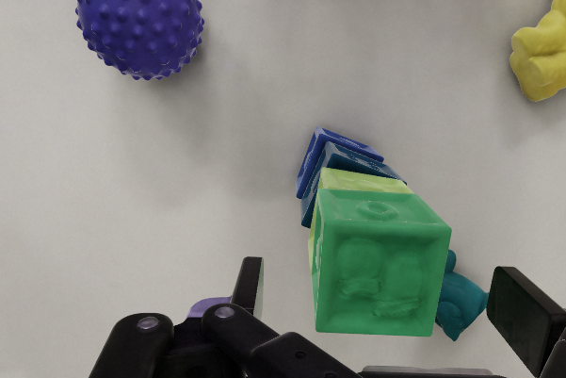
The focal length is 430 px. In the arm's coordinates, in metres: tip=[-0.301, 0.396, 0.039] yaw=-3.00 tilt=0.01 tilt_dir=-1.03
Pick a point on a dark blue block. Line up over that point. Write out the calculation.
Dark blue block: pixel (337, 158)
Where the gripper would land: (367, 257)
Error right in the image: about -0.005 m
Error up in the image: about 0.023 m
Image right, in the arm's axes = (cos(yaw), sin(yaw)) = (cos(-3.00), sin(-3.00)) = (-0.990, -0.141)
Image up, in the arm's axes = (-sin(yaw), cos(yaw)) = (0.141, -0.990)
Move = error right * image right + error up * image up = -0.005 * (-0.990, -0.141) + 0.023 * (0.141, -0.990) = (0.008, -0.022) m
New position = tip + move = (-0.301, 0.396) + (0.008, -0.022) = (-0.293, 0.374) m
Length of the move = sqrt(0.008^2 + (-0.022)^2) = 0.023 m
Lined up to begin with (within 0.02 m)? 0.023 >= 0.02, so no
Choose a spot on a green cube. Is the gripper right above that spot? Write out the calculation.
Green cube: pixel (356, 245)
Where the gripper would land: (367, 257)
Error right in the image: about -0.005 m
Error up in the image: about 0.006 m
Image right, in the arm's axes = (cos(yaw), sin(yaw)) = (cos(-3.00), sin(-3.00)) = (-0.990, -0.141)
Image up, in the arm's axes = (-sin(yaw), cos(yaw)) = (0.141, -0.990)
Move = error right * image right + error up * image up = -0.005 * (-0.990, -0.141) + 0.006 * (0.141, -0.990) = (0.006, -0.005) m
New position = tip + move = (-0.301, 0.396) + (0.006, -0.005) = (-0.295, 0.391) m
Length of the move = sqrt(0.006^2 + (-0.005)^2) = 0.008 m
Lined up (within 0.02 m)? 0.008 < 0.02, so yes
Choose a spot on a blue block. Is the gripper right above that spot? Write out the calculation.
Blue block: pixel (305, 173)
Where the gripper would land: (367, 257)
Error right in the image: about -0.023 m
Error up in the image: about 0.000 m
Image right, in the arm's axes = (cos(yaw), sin(yaw)) = (cos(-3.00), sin(-3.00)) = (-0.990, -0.141)
Image up, in the arm's axes = (-sin(yaw), cos(yaw)) = (0.141, -0.990)
Move = error right * image right + error up * image up = -0.023 * (-0.990, -0.141) + 0.000 * (0.141, -0.990) = (0.023, 0.003) m
New position = tip + move = (-0.301, 0.396) + (0.023, 0.003) = (-0.278, 0.399) m
Length of the move = sqrt(0.023^2 + 0.003^2) = 0.023 m
Lined up (within 0.02 m)? 0.023 >= 0.02, so no
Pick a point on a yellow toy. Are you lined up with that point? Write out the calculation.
Yellow toy: pixel (546, 60)
Where the gripper would land: (367, 257)
Error right in the image: about 0.156 m
Error up in the image: about 0.090 m
Image right, in the arm's axes = (cos(yaw), sin(yaw)) = (cos(-3.00), sin(-3.00)) = (-0.990, -0.141)
Image up, in the arm's axes = (-sin(yaw), cos(yaw)) = (0.141, -0.990)
Move = error right * image right + error up * image up = 0.156 * (-0.990, -0.141) + 0.090 * (0.141, -0.990) = (-0.142, -0.111) m
New position = tip + move = (-0.301, 0.396) + (-0.142, -0.111) = (-0.443, 0.285) m
Length of the move = sqrt((-0.142)^2 + (-0.111)^2) = 0.180 m
Lined up (within 0.02 m)? 0.180 >= 0.02, so no
